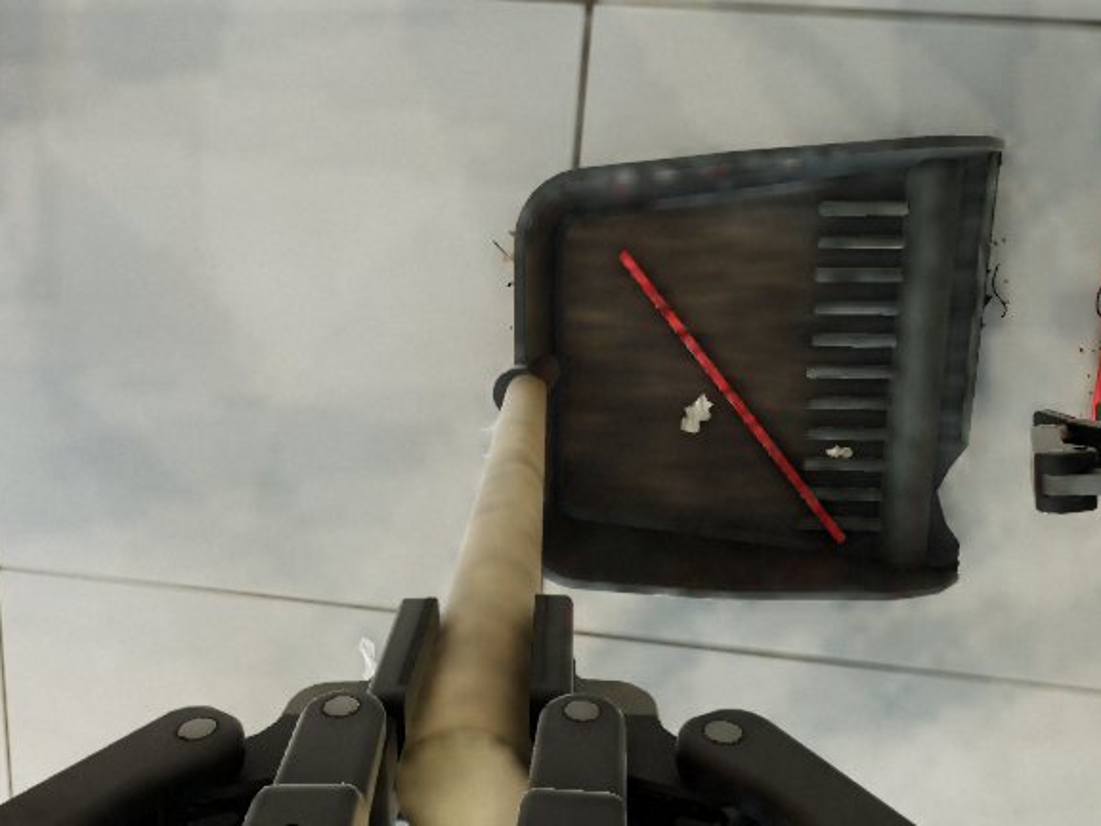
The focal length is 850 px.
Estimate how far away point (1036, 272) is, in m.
0.50
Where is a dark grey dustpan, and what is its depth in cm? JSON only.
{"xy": [878, 343], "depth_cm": 48.3}
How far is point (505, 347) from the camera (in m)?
0.55
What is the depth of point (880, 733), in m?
0.58
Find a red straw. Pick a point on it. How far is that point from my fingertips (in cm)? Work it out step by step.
Where the fingertips would meet: pixel (487, 644), depth: about 16.4 cm
Red straw: pixel (817, 509), depth: about 50.0 cm
Forward = object depth - fingertip depth = 50.0 - 16.4 = 33.6 cm
Right of the fingertips: about 18.4 cm
Down from the fingertips: about 1.2 cm
Straight-line distance = sqrt(forward^2 + right^2 + down^2) = sqrt(33.6^2 + 18.4^2 + 1.2^2) = 38.3 cm
